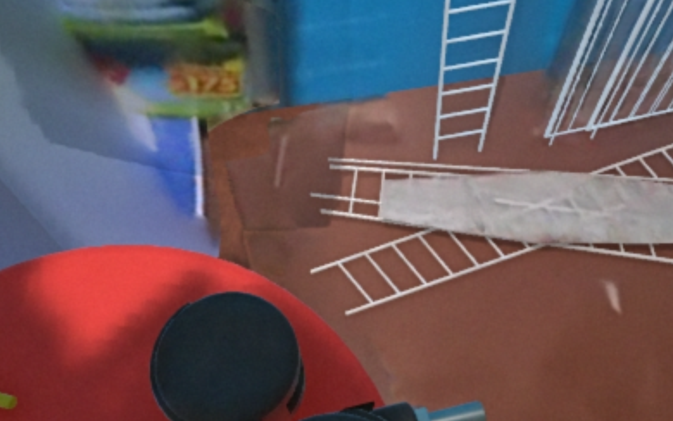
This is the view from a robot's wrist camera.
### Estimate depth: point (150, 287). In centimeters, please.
25 centimeters

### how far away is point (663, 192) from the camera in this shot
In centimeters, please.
78 centimeters

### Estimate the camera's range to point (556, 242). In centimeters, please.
74 centimeters

